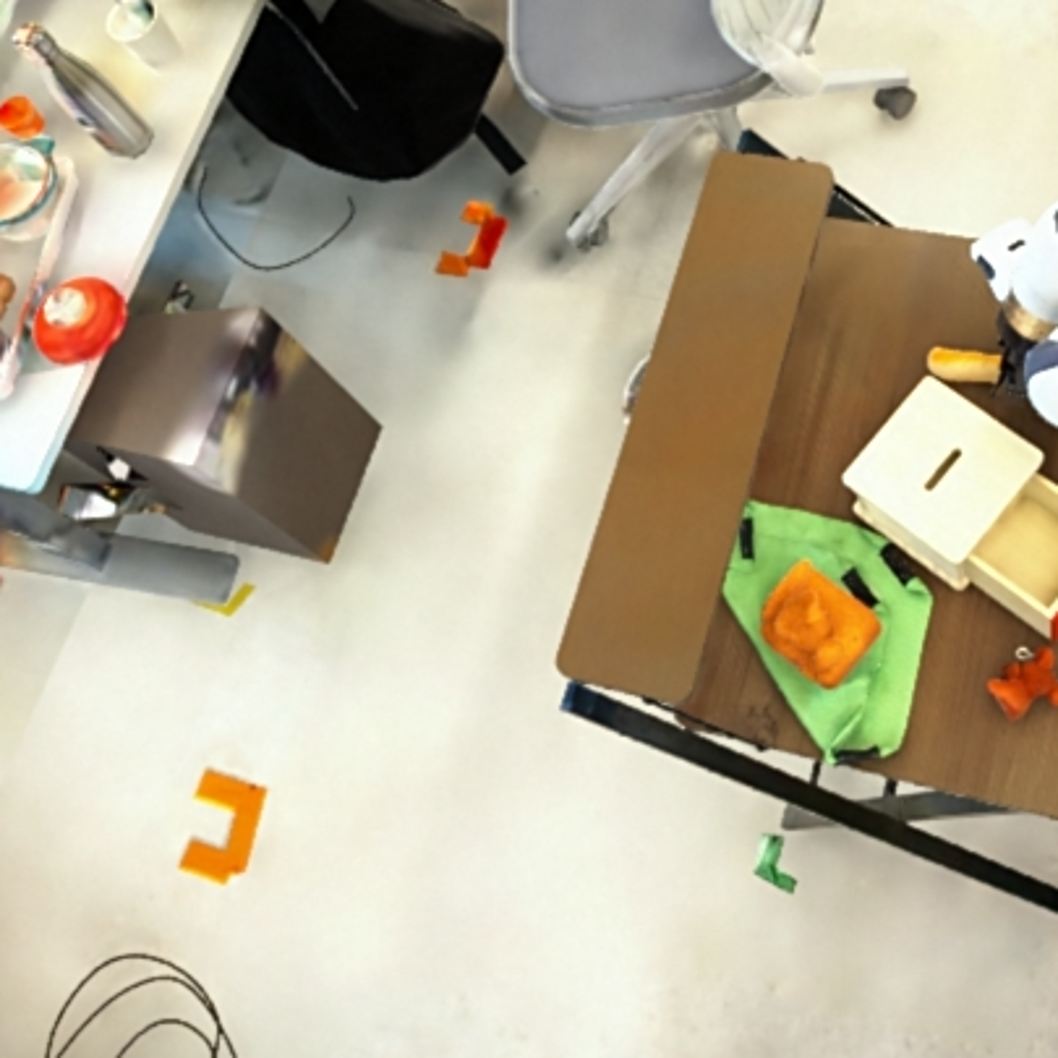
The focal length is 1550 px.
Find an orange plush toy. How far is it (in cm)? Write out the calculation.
Position in the image: (1035, 675)
Edges: (993, 694), (1052, 671)
Size in the image = √((1052 − 993)² + (694 − 671)²) = 63 px
Actual size ≈ 6.6 cm
Depth = focal length × actual size ÷ size in the image = 1550 × 6.6 ÷ 63 = 162.4 cm
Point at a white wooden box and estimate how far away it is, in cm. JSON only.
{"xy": [949, 463], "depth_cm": 170.8}
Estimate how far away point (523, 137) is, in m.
2.887
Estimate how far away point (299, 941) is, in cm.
233.4
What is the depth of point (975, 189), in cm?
266.6
